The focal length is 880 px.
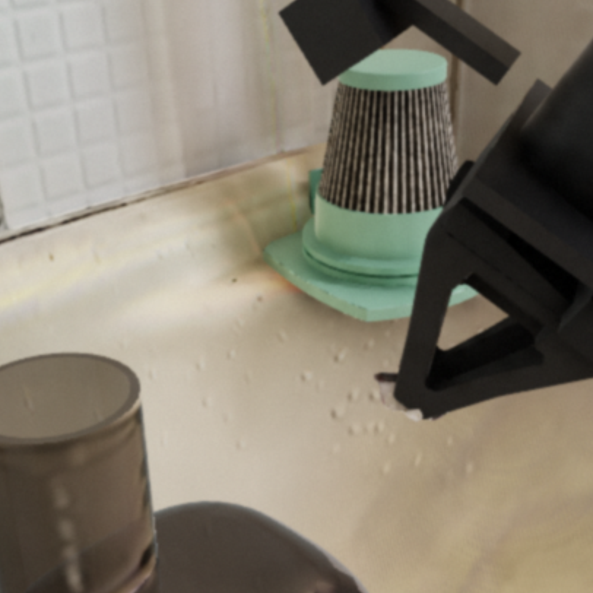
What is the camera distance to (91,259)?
1.276 ft

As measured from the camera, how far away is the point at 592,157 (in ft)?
0.77

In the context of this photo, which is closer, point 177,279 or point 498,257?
point 498,257

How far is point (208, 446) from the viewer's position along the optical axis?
16.85 inches

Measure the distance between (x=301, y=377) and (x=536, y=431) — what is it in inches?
4.55

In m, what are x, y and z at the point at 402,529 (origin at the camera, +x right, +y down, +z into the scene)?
(0.053, 0.117, 0.441)

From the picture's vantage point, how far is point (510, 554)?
0.43 metres

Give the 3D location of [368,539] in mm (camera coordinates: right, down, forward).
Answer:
(37, 123, 444)

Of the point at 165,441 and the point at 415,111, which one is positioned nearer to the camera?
the point at 415,111

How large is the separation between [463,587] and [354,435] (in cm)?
9.4

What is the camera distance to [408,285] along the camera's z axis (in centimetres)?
40.1

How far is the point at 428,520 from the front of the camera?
17.29 inches

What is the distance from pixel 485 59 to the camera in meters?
0.25

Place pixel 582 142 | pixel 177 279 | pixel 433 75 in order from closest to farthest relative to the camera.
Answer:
1. pixel 582 142
2. pixel 433 75
3. pixel 177 279

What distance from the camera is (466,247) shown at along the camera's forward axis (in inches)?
10.06

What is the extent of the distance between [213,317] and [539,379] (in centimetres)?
18.7

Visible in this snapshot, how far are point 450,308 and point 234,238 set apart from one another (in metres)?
0.11

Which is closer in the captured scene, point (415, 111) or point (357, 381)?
point (415, 111)

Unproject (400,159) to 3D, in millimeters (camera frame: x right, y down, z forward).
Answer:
(45, -59, 386)

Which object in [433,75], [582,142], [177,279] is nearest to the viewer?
[582,142]

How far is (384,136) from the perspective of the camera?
387 mm

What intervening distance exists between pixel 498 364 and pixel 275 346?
159 millimetres

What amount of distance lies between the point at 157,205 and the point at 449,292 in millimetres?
179
